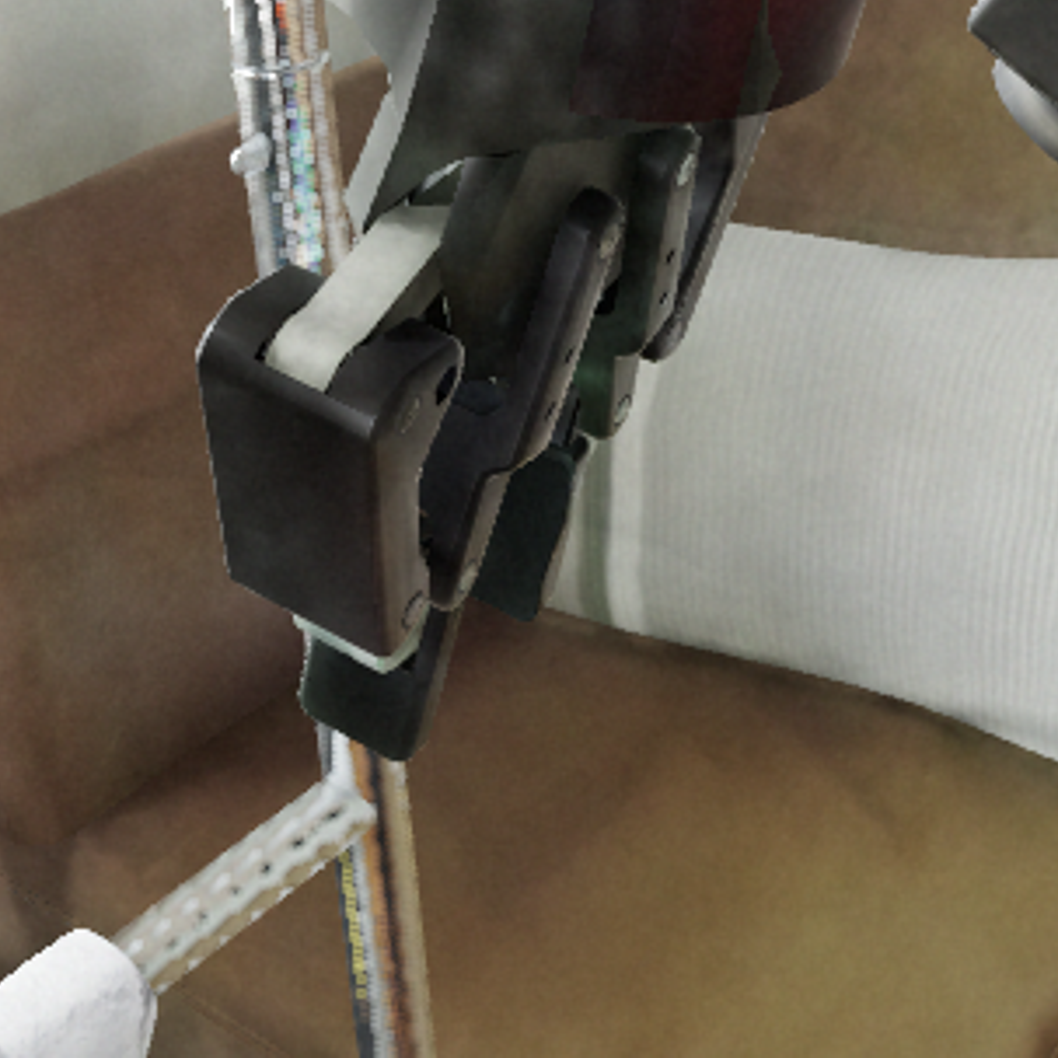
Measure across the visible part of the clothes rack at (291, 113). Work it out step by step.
Physical size: about 2.4 cm
Opposite edges: (231, 42), (327, 31)
Size in the image = sqrt((327 - 231)^2 + (42 - 31)^2) = 97 px
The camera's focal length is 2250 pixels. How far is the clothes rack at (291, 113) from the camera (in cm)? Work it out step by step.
Distance = focal length * physical size / size in the image = 2250 * 2.4 / 97 = 55.7 cm
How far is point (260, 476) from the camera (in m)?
0.294
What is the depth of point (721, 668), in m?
1.445
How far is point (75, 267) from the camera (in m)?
1.391
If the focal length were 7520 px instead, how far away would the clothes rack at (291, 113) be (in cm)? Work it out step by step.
Distance = focal length * physical size / size in the image = 7520 * 2.4 / 97 = 186.1 cm
